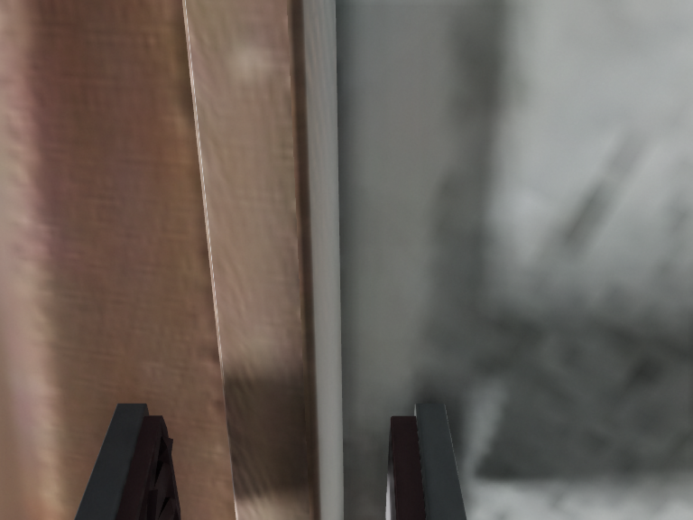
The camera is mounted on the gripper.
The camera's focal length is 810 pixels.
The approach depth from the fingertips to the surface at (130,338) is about 0.013 metres.
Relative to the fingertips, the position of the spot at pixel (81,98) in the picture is higher.
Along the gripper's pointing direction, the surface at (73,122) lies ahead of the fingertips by 0.017 metres.
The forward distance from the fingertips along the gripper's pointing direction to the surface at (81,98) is 0.017 metres.
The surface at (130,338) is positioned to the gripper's left.
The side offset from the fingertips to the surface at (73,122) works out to 0.023 metres left.
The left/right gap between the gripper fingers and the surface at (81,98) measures 0.022 metres left.
